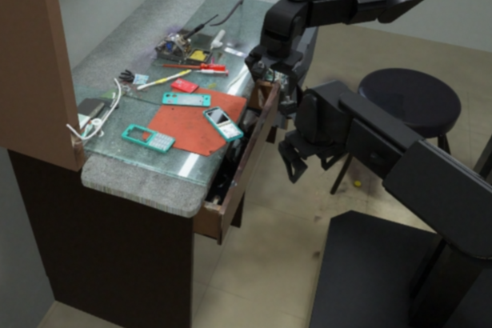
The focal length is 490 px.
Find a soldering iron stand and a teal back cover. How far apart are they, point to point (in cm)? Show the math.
Soldering iron stand: at (174, 41), depth ≈ 144.0 cm
Teal back cover: at (182, 98), depth ≈ 132.0 cm
Difference in the image plane ≈ 17.4 cm
Depth difference = 144.0 − 132.0 = 12.0 cm
Distance = √(difference in the image plane² + depth difference²) = √(17.4² + 12.0²) = 21.1 cm
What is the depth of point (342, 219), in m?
1.686
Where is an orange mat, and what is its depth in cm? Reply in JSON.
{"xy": [181, 120], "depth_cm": 125.4}
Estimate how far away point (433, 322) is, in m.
1.357
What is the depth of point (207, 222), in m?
1.131
